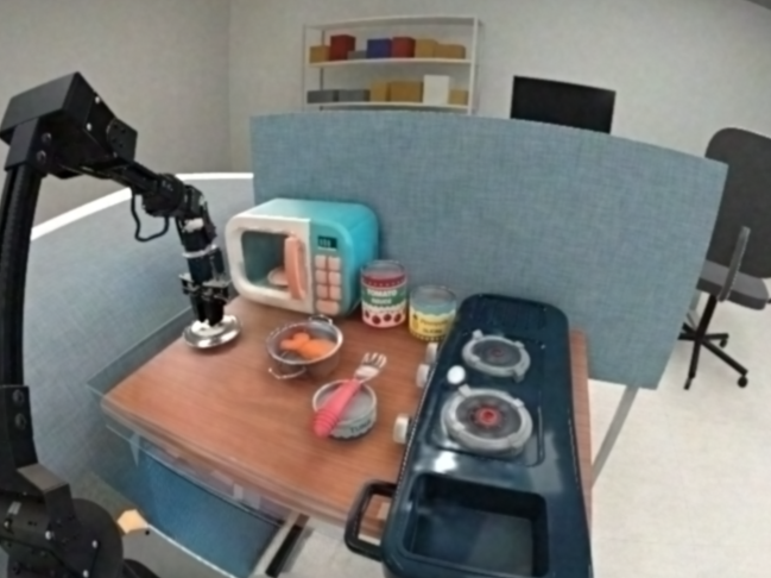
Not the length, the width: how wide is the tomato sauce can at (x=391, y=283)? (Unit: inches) 2.4
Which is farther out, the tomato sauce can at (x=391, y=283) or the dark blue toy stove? tomato sauce can
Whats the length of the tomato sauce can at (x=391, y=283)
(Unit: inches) 4.1
